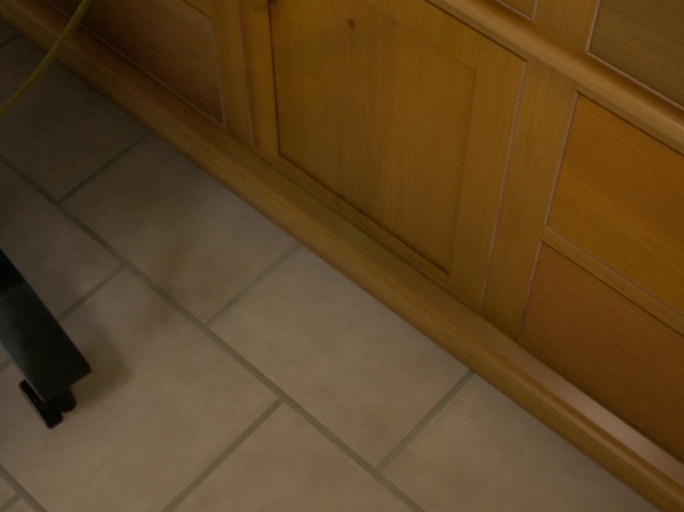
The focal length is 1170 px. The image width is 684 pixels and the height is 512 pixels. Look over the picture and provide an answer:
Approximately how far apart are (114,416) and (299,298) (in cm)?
29.4

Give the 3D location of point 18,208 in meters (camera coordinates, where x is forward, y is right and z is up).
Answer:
(1.701, -0.470, 0.070)

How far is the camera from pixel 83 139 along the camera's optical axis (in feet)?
5.807

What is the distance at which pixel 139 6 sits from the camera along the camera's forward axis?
5.234 ft

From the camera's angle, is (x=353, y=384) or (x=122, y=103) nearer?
(x=353, y=384)

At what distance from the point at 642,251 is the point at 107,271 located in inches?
30.92

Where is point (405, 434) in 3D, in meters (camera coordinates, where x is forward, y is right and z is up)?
(1.495, 0.081, -0.228)

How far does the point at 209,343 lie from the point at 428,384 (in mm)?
298

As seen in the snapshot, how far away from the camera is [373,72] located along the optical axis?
4.292 feet

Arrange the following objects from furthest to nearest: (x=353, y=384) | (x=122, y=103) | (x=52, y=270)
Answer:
(x=122, y=103), (x=52, y=270), (x=353, y=384)

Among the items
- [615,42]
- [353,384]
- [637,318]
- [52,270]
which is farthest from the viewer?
[52,270]

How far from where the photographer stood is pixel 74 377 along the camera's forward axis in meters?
1.408

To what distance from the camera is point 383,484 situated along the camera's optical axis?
1.459 metres

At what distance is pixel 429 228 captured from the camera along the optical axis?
144.7cm

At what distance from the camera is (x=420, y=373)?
5.061 feet

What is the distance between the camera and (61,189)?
5.638 feet

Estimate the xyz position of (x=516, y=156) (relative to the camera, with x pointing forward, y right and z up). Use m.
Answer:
(1.216, 0.182, 0.104)

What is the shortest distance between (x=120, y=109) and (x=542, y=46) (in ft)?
3.002

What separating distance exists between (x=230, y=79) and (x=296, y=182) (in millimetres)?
170

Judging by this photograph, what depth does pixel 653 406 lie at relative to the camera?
1348 mm

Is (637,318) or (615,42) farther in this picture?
(637,318)

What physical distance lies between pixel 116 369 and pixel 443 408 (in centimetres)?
43.4

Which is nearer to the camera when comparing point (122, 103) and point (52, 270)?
point (52, 270)
